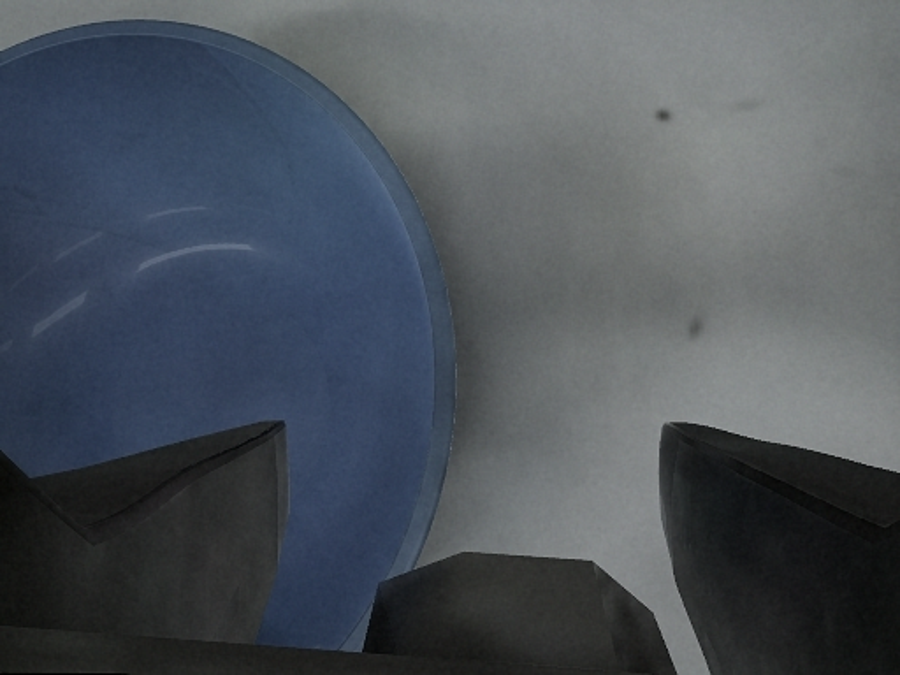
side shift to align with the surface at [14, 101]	left 0.088 metres
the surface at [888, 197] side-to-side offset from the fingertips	right 0.085 metres
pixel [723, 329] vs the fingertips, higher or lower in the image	higher
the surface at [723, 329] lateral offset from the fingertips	right 0.053 metres
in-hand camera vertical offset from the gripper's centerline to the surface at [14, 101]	up 0.044 metres
